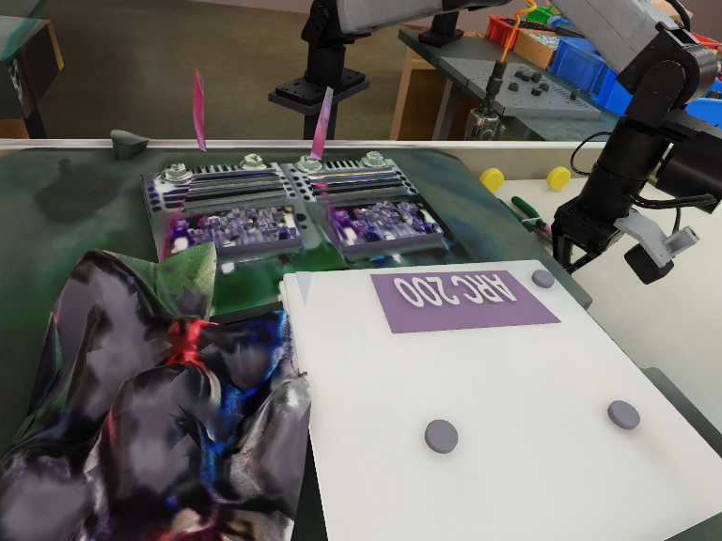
**How far back from the lens is point [127, 150]? Round it. Say it as you would aloud.**
Fifty-four centimetres.

**which is nearer, point [584, 118] or point [489, 338]**
Point [489, 338].

**How far is it from point [197, 287] over to point [584, 118]? Round it. Say it as you would aloud.**
Eighty-eight centimetres.

**Estimate the camera's range to point [479, 316]. Round it. Say it as you would aloud.**
Thirty-five centimetres.

**How far into the scene is point [197, 287], counting from the camera? Round it. Say it as you would aloud.**
Thirty-six centimetres.

**i need the depth for point [305, 489]
Round it. Say it as you would aloud.**
Twenty-nine centimetres.

**What is the Euclidean distance between point [479, 316] and point [127, 150]? Round it. Say it as you would aloud.**
Forty-four centimetres.

